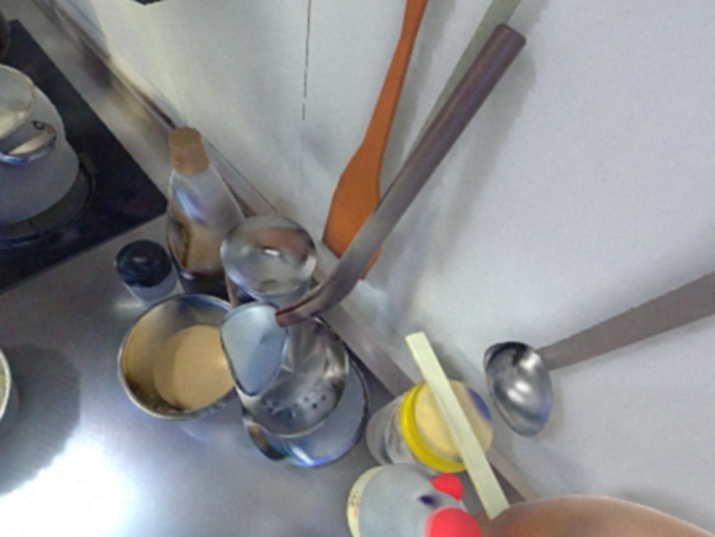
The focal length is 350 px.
Identify the one closer to the camera: the steel soup ladle at pixel (x=517, y=367) or the metal utensil at pixel (x=266, y=347).
A. the steel soup ladle
B. the metal utensil
Answer: A
Which of the two, the grey jug at pixel (x=389, y=515) or the cream stick at pixel (x=421, y=356), is further from the camera?
A. the cream stick
B. the grey jug
Answer: A
As seen in the photo, which lies farther from the camera: the spot at pixel (x=280, y=406) or the spot at pixel (x=407, y=478)?
A. the spot at pixel (x=280, y=406)
B. the spot at pixel (x=407, y=478)
Answer: A
